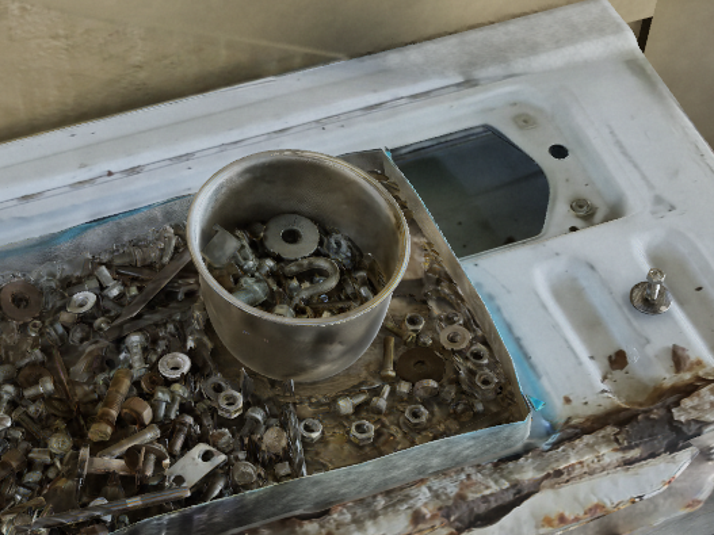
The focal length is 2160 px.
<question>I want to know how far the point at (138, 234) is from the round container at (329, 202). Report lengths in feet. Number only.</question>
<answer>0.5</answer>
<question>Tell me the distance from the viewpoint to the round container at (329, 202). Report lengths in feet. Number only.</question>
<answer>4.6</answer>
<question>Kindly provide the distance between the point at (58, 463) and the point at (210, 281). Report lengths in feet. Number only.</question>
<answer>0.5</answer>
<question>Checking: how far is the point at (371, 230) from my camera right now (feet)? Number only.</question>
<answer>4.5</answer>
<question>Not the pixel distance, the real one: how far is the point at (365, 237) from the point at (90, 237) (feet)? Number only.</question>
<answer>0.6</answer>
